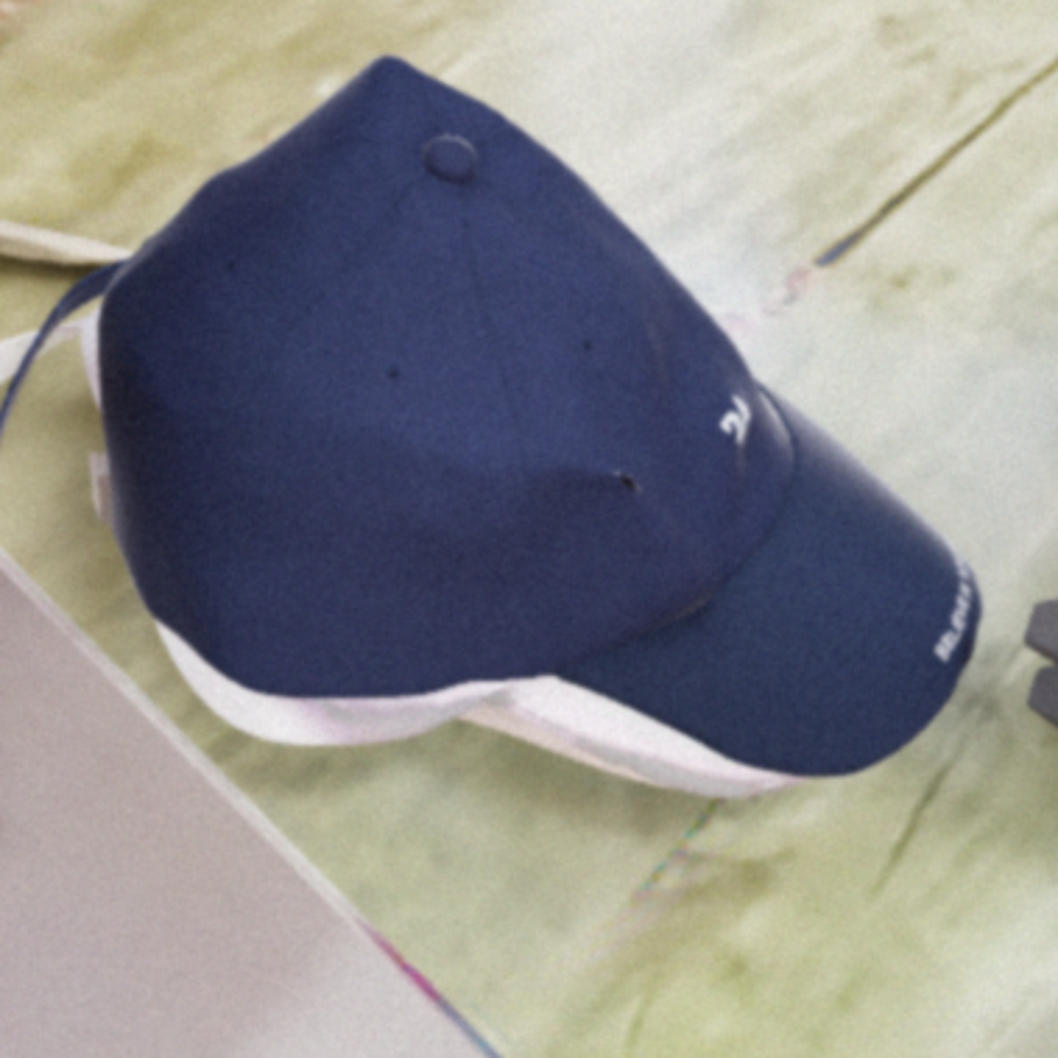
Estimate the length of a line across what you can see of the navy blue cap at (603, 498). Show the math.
Real span ≈ 28.9 cm
Opposite edges: (95, 270), (968, 662)
Span in the image = √((968 - 95)² + (662 - 270)²) = 957 px
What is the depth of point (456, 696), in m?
0.540
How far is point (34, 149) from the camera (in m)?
0.718
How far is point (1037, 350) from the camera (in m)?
0.690
